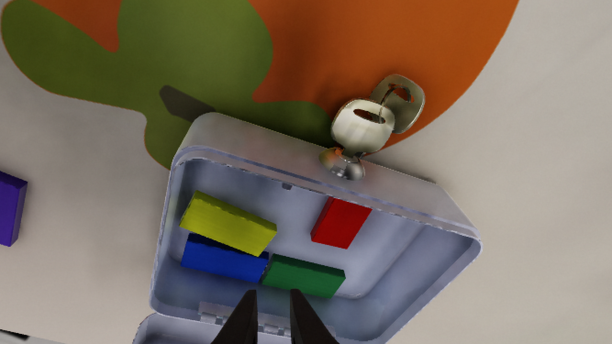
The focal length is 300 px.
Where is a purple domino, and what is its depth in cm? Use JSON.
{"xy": [1, 202], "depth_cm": 14.4}
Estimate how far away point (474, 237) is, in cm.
11.6
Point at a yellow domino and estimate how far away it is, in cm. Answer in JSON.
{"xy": [205, 212], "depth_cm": 14.4}
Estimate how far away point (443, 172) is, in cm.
14.7
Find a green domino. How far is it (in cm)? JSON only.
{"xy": [310, 283], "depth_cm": 17.6}
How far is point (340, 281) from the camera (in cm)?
17.5
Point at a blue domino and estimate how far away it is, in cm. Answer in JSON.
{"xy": [222, 260], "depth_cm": 16.3}
